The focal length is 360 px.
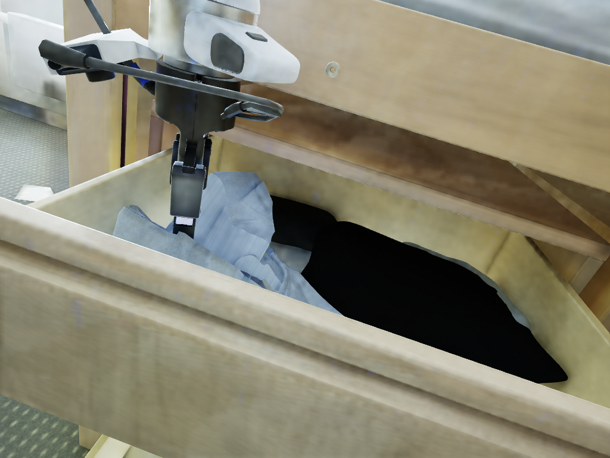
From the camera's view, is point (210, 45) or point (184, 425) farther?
point (184, 425)

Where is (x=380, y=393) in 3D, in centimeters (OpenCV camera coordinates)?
(5.2, 11.3, 24.8)

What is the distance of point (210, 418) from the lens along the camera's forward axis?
0.29 meters

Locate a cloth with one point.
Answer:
[505, 299]

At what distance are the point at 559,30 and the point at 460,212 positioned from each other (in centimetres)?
22.3

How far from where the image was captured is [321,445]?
0.905ft

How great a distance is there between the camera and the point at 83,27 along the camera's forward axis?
1.381ft

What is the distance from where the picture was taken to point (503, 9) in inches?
13.75

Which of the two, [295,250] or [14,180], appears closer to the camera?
[295,250]

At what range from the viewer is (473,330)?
470mm

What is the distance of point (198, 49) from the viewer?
279 millimetres

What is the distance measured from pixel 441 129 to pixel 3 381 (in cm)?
48.8

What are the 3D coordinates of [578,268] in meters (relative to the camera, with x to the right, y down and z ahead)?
(0.371, 0.054, 0.491)

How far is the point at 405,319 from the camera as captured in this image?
47.1 centimetres

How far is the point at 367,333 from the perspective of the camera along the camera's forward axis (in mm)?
234

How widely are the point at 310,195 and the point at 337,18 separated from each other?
37.4 centimetres

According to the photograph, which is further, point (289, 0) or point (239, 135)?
point (239, 135)

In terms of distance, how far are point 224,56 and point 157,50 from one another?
0.06m
